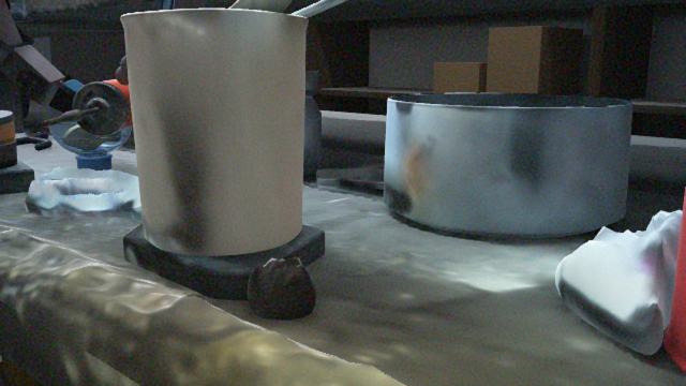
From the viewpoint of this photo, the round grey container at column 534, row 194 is 36.4 centimetres away.
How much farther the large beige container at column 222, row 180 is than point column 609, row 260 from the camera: 4.4 centimetres.
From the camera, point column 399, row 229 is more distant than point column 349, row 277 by 8.6 centimetres.
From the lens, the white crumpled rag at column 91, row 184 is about 45.4 centimetres away.
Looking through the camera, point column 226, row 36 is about 26.5 centimetres away.
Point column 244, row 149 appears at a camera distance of 28.8 centimetres.
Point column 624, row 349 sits 23.5 centimetres from the camera.
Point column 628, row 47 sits 207.3 centimetres from the camera.
